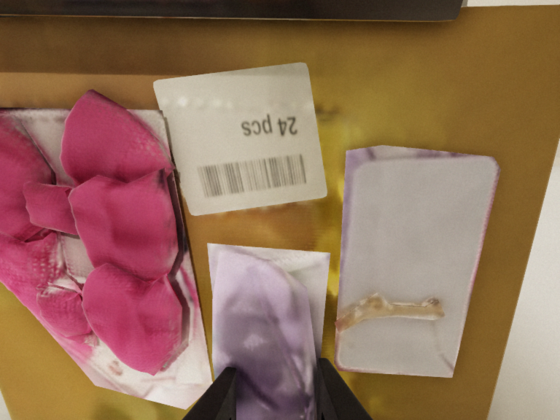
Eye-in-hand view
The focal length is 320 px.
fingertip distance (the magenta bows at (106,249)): 70 mm
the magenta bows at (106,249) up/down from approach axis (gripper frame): up: 39 mm
